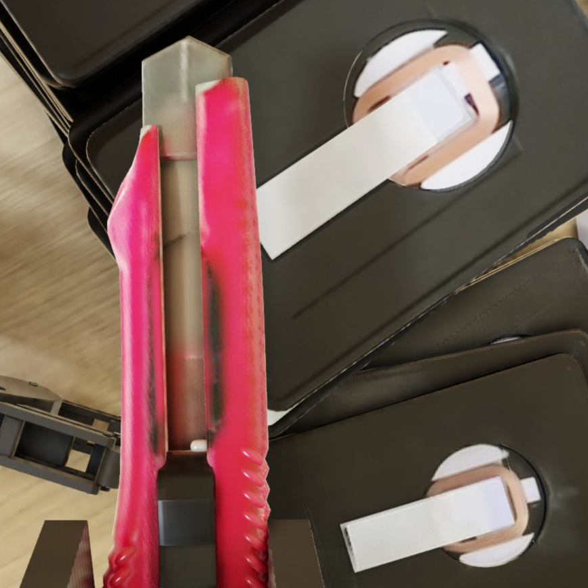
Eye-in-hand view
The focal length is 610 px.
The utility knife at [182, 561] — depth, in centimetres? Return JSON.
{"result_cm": 10.6}

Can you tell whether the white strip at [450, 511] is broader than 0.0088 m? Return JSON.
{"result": true}

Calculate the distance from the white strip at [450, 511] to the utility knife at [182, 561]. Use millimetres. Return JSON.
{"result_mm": 182}

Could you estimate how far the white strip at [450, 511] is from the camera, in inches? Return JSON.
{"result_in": 10.0}

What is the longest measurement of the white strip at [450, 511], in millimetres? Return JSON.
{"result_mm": 69}

